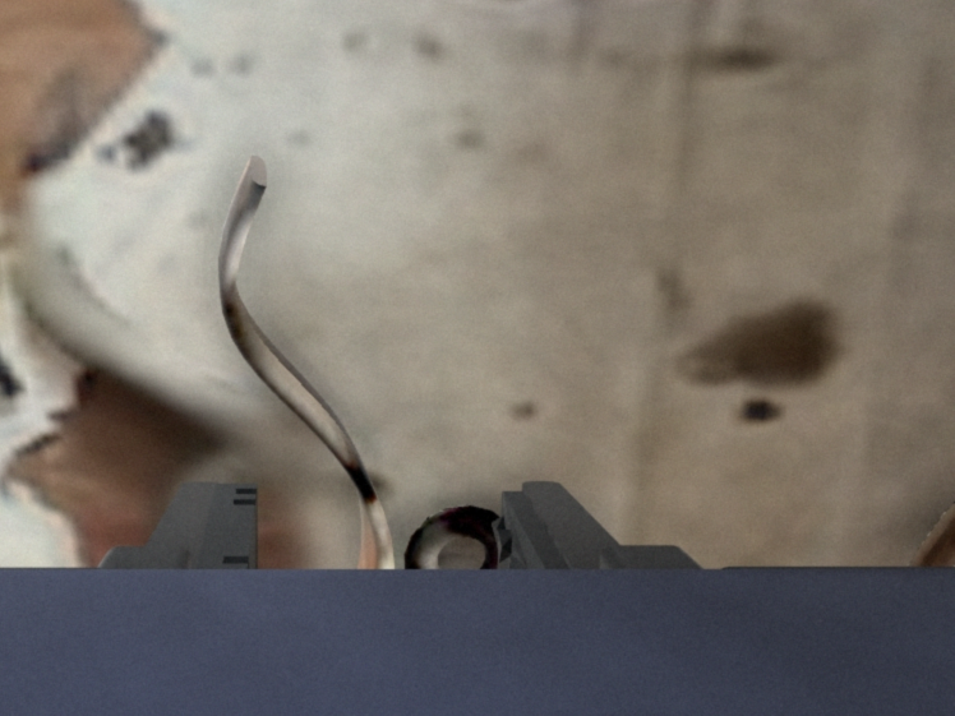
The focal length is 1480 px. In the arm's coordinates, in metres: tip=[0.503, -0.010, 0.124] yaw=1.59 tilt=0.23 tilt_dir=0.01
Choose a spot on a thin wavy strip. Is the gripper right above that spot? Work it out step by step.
Thin wavy strip: at (290, 391)
Spot straight below the gripper: (358, 410)
Error right in the image ≈ -0.008 m
Error up in the image ≈ 0.010 m
Image right, in the arm's axes = (cos(yaw), sin(yaw)) = (cos(1.59), sin(1.59)) = (-0.019, 1.000)
Image up, in the arm's axes = (-sin(yaw), cos(yaw)) = (-1.000, -0.019)
Move = error right × image right + error up × image up = -0.008 × (-0.019, 1.000) + 0.010 × (-1.000, -0.019) = (-0.010, -0.008) m
Goal = tip + move = (0.503, -0.010) + (-0.010, -0.008) = (0.493, -0.018) m
Distance to move = √((-0.010)² + (-0.008)²) = 0.013 m
Lined up (within 0.02 m)? 0.013 < 0.02, so yes
